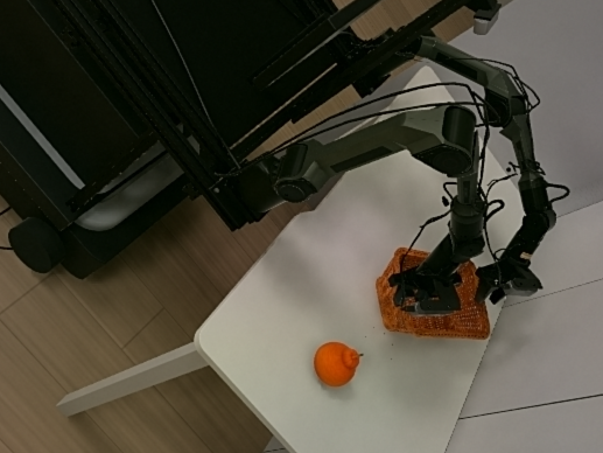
Q: Camera distance of the orange at x=334, y=371?
A: 4.2 feet.
Q: How far is the spot at pixel x=147, y=245 from where the picture was taken?
A: 6.7 feet.
Q: Does the spot at pixel x=65, y=249 sit beyond the 14 feet mark from the camera? Reply YES or NO.
A: NO.
Q: Would you say the spot at pixel x=224, y=413 is behind the spot at pixel x=39, y=425, depth-wise, from the camera's view? Reply YES or NO.
A: YES.
Q: does the spot at pixel x=212, y=397 sit closer to the lens than the spot at pixel x=51, y=422 does
Reply YES or NO.
A: NO.
Q: At what distance from the camera does the spot at pixel x=502, y=237 appear?
A: 6.3 feet.
Q: How far are the orange at x=334, y=371 and the spot at pixel x=147, y=245 from each other?
A: 3.2 feet.
